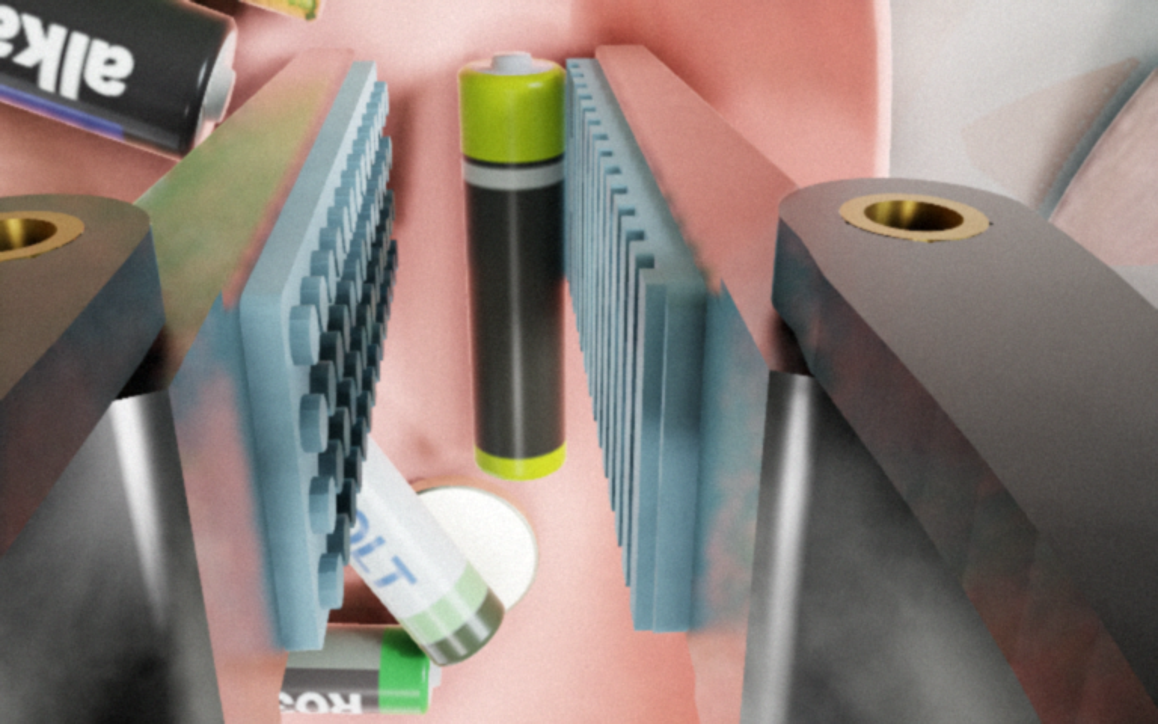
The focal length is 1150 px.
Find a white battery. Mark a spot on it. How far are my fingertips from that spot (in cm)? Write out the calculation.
Where the fingertips would meet: at (479, 177), depth ≈ 11.2 cm
White battery: at (415, 561), depth ≈ 12.3 cm
Forward = object depth - fingertip depth = 12.3 - 11.2 = 1.1 cm
Right of the fingertips ≈ -0.8 cm
Down from the fingertips ≈ 3.9 cm
Total distance = sqrt(forward^2 + right^2 + down^2) = sqrt(1.1^2 + (-0.8)^2 + 3.9^2) = 4.1 cm
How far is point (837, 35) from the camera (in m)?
0.098
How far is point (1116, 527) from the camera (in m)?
0.027
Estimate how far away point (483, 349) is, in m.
0.118
